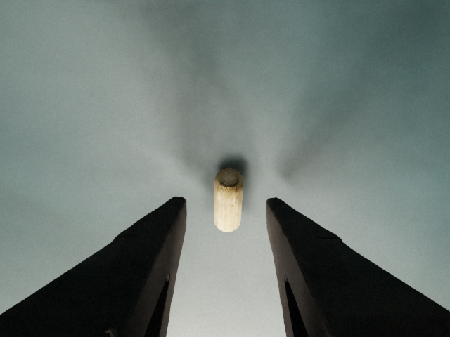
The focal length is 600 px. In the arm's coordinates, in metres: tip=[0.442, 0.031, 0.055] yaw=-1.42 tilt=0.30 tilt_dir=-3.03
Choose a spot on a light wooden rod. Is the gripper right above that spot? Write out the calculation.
Light wooden rod: at (229, 182)
Spot straight below the gripper: (226, 191)
Offset right in the image: about 0.001 m
Offset up in the image: about 0.002 m
Image right, in the arm's axes = (cos(yaw), sin(yaw)) = (cos(-1.42), sin(-1.42)) = (0.150, -0.989)
Image up, in the arm's axes = (-sin(yaw), cos(yaw)) = (0.989, 0.150)
Move = offset right * image right + offset up * image up = 0.001 * (0.150, -0.989) + 0.002 * (0.989, 0.150) = (0.002, -0.001) m
Target = tip + move = (0.442, 0.031) + (0.002, -0.001) = (0.444, 0.030) m
Distance to move = sqrt(0.002^2 + (-0.001)^2) = 0.002 m
Lined up (within 0.02 m)? 0.002 < 0.02, so yes
